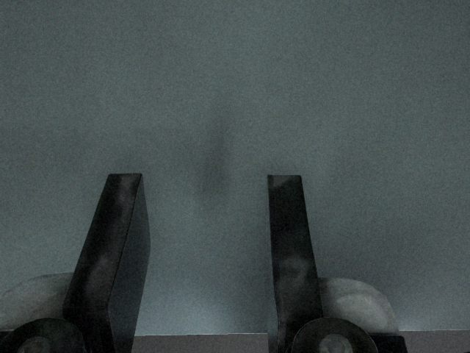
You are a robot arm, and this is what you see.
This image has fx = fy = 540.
**Question:** what sideways move puts the gripper in line with pixel (272, 23)?
**Answer:** right 1.5 cm

**Question:** Pixel (71, 178), relative to the gripper: left side or right side?
**Answer:** left

**Question:** Does pixel (415, 209) lie on the left-hand or right-hand side of the gripper?
**Answer:** right

**Question:** Still short of pixel (71, 178) after the jaws advance 5 cm straight ahead?
**Answer:** nope

